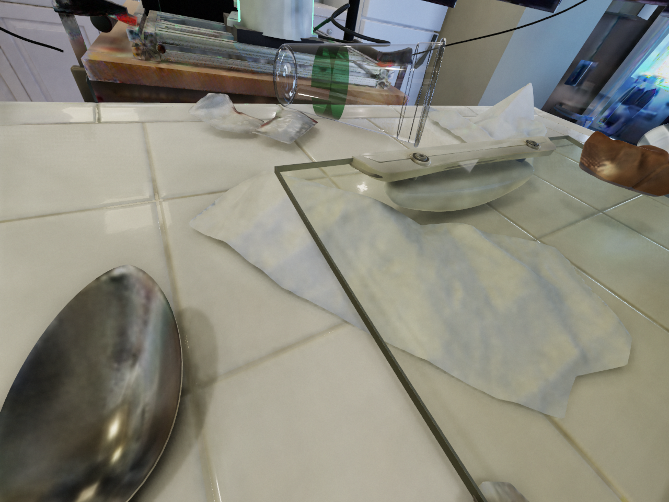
Comparing the point at <357, 407> with the clear container at <381, 73>, the nearer to the camera is the point at <357, 407>.
Comparing the point at <0, 281> with the point at <29, 201>, the nearer to the camera is the point at <0, 281>.
Between the point at <270, 183> and the point at <194, 147>, the one that lies farther from the camera is the point at <194, 147>.
The crumpled packet at <282, 128> sits 22 centimetres from the camera.
